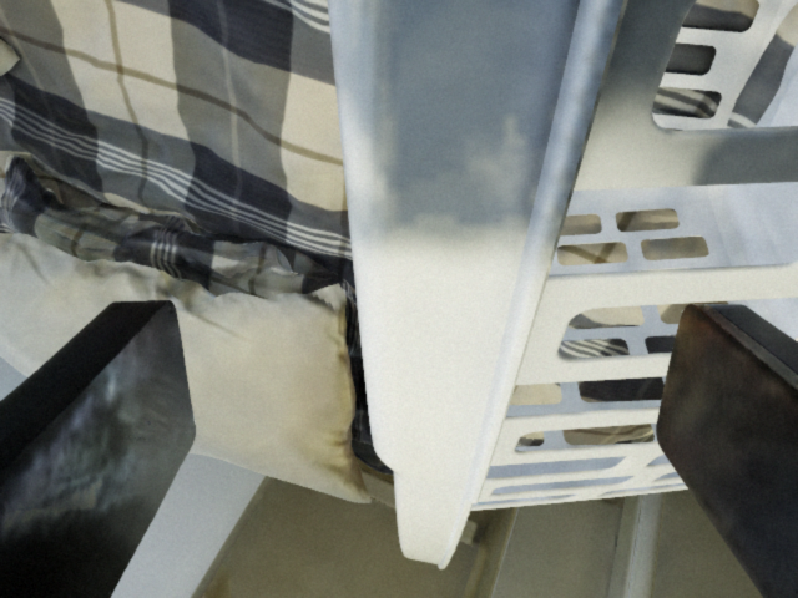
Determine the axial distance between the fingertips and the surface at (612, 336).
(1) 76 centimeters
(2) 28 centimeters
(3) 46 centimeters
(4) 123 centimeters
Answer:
2
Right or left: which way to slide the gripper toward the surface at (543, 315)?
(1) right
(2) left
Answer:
1
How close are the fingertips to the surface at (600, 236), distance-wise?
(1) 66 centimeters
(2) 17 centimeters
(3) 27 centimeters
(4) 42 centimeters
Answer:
4
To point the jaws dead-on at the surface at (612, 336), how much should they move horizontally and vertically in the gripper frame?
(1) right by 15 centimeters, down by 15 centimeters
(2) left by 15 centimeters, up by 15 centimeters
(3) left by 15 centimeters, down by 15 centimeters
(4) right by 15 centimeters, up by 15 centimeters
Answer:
1
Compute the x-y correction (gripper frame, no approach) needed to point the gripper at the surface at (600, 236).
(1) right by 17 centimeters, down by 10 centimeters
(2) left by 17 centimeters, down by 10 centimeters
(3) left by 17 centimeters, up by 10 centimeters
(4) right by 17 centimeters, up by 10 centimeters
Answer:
1
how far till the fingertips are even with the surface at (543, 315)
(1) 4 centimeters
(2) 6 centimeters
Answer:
1
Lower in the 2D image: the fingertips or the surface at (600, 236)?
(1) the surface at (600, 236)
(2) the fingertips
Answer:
2
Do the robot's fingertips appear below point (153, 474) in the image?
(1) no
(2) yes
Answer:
1
